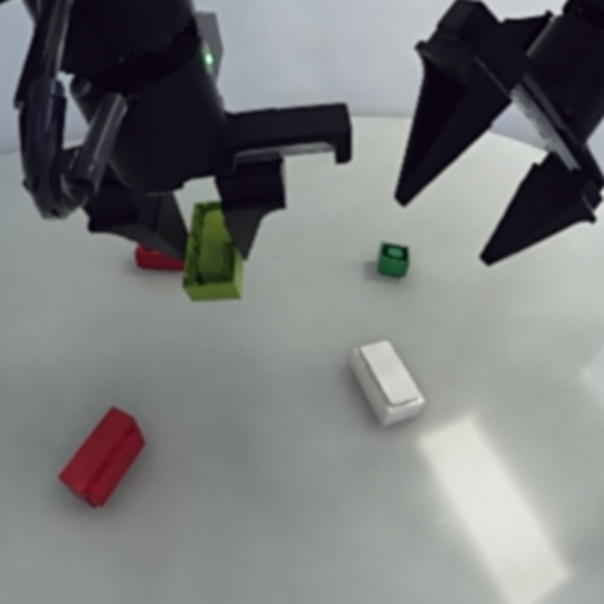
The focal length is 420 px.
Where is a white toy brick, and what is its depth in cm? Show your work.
Location: (385, 365)
Opposite edges: (364, 392), (406, 371)
Size in pixels = √((406 − 364)² + (392 − 371)²) = 47 px
Physical size ≈ 3.7 cm
Distance from the camera = focal length × physical size ÷ size in pixels = 420 × 3.7 ÷ 47 = 33.1 cm
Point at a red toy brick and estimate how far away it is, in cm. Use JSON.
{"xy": [99, 455], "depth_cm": 22.5}
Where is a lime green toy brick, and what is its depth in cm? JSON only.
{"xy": [216, 260], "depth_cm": 24.1}
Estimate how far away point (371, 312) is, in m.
0.392
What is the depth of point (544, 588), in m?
0.194
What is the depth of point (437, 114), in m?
0.188
